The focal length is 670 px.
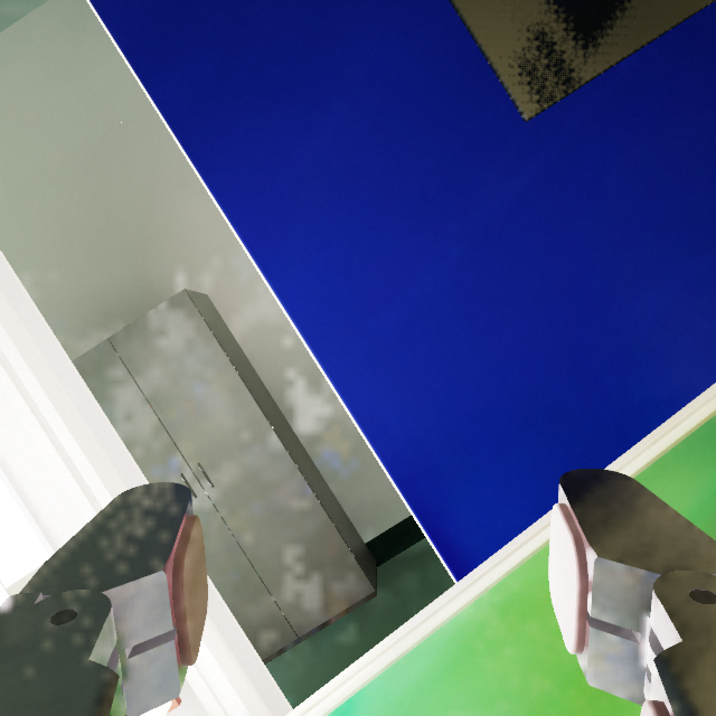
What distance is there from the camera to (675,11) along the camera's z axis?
0.63 meters

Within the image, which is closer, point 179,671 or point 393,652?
point 179,671

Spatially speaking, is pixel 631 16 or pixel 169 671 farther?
pixel 631 16

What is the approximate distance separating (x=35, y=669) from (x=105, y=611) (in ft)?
0.06

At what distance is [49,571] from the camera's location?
0.14 metres

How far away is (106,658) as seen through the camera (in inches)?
4.92

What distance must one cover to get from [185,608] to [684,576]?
0.11m

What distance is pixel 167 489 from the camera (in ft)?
0.60

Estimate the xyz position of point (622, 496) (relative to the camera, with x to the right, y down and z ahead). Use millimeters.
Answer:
(67, 35, 169)

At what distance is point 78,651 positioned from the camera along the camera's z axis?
11.7cm

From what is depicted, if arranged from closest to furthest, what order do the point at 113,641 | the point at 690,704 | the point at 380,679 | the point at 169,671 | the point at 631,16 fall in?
the point at 690,704, the point at 113,641, the point at 169,671, the point at 380,679, the point at 631,16

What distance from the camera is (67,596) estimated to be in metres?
0.13

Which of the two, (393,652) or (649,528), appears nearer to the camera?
(649,528)

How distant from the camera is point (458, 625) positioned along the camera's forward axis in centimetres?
52.0

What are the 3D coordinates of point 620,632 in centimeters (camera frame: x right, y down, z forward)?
(5.7, 6.0, 14.6)

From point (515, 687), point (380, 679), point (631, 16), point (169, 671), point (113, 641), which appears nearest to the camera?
point (113, 641)

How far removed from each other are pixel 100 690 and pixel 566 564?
10.5 centimetres

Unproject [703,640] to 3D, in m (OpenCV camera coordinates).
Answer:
(0.059, 0.049, 0.115)

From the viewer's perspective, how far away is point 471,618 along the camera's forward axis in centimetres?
51.7

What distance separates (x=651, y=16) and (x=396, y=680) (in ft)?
2.08

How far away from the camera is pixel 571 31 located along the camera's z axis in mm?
635

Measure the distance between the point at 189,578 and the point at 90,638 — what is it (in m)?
0.04

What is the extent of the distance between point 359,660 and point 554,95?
0.55m
